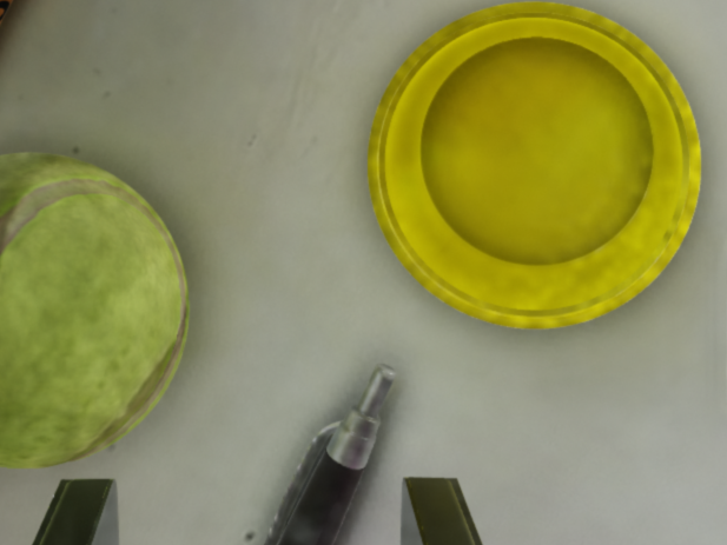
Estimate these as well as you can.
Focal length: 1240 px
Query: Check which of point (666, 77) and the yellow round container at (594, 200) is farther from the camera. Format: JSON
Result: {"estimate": "yellow round container at (594, 200)"}
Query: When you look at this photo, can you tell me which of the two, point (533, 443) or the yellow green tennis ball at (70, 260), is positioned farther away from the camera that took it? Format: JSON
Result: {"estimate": "point (533, 443)"}
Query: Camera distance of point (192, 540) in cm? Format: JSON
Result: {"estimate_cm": 28.9}
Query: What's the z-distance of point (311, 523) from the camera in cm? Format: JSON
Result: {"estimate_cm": 27.1}
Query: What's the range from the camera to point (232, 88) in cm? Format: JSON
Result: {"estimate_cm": 26.6}
